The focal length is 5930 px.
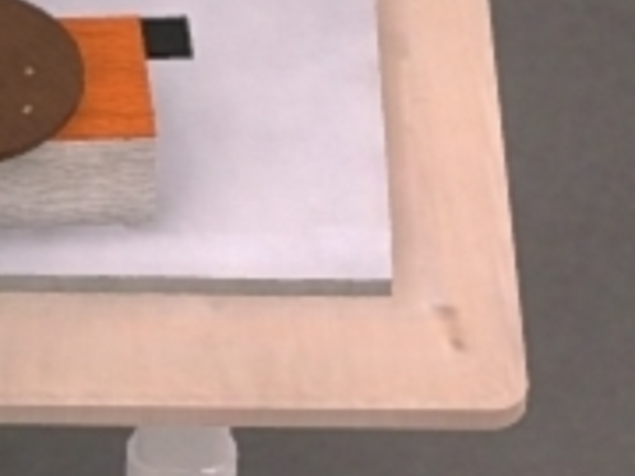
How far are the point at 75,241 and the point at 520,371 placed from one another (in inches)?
11.25

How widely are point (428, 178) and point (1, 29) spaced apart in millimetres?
290

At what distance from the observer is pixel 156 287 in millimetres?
3643

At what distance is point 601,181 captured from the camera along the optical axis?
4719 mm

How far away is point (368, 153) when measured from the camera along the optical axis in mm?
3726

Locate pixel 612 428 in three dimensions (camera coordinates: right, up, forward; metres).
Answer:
(0.223, -0.144, 4.500)

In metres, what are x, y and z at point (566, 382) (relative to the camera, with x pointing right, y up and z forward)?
(0.190, -0.110, 4.537)

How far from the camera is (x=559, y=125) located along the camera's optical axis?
4770 mm

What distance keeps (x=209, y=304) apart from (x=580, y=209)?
3.566ft

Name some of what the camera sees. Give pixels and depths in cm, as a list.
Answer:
- box (82, 185): 363.7 cm

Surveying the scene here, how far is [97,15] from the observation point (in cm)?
381.8

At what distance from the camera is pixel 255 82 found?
3774 millimetres

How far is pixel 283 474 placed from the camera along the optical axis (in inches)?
174.96

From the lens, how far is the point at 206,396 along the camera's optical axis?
11.740ft
